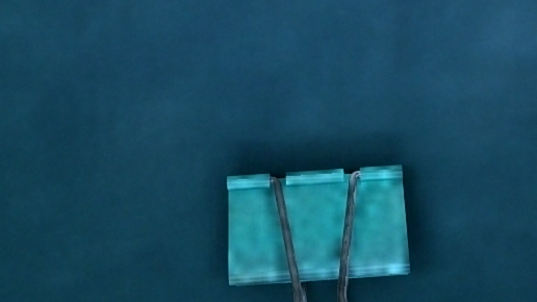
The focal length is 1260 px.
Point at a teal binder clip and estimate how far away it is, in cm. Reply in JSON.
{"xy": [265, 240], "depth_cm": 22.3}
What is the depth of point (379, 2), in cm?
22.8
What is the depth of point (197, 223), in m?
0.234
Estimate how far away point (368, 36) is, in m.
0.229
